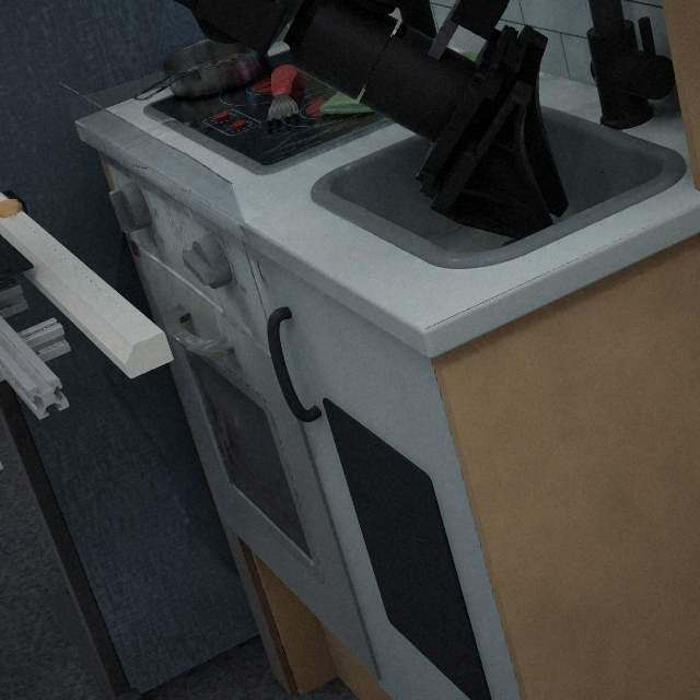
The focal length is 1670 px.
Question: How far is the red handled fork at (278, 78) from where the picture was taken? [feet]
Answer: 4.5 feet

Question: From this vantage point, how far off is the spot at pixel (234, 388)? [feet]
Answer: 4.6 feet

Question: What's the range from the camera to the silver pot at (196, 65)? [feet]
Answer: 4.9 feet

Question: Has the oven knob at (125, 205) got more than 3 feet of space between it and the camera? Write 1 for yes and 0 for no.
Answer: 1

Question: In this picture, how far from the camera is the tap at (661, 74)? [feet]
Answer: 3.6 feet

